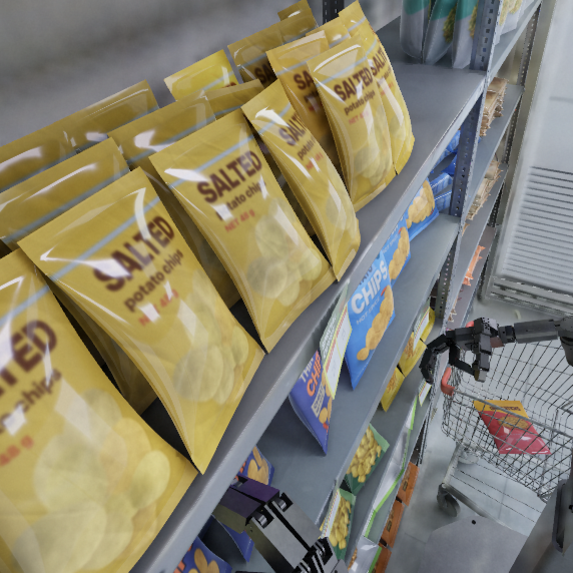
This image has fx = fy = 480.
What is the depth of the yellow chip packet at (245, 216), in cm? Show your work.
Physical span ≈ 19.5 cm
Edges: (194, 133), (303, 311)
Apparent span = √((303 − 194)² + (311 − 133)²) = 209 px
Depth = focal length × physical span ÷ apparent span = 480 × 19.5 ÷ 209 = 44.8 cm
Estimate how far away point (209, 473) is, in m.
0.35
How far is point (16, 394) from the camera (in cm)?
24.7
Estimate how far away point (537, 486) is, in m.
1.94
